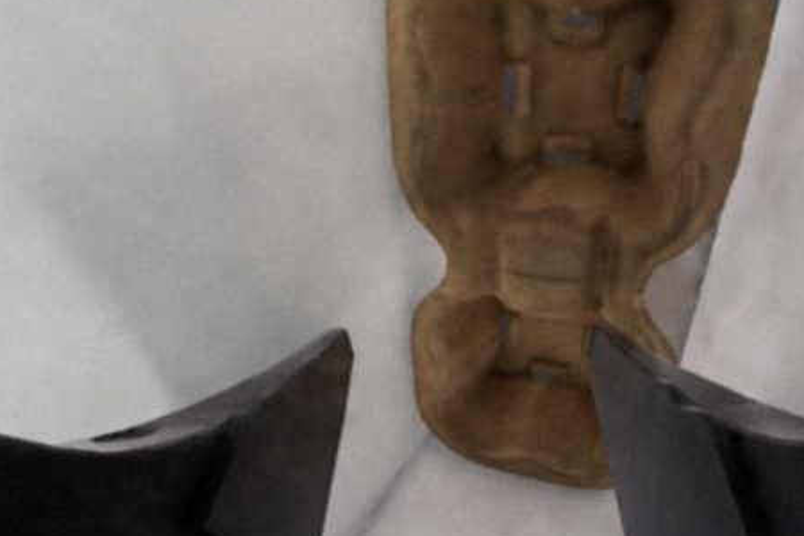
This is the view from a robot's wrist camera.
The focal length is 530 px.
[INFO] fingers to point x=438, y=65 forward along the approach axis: 7.3 cm
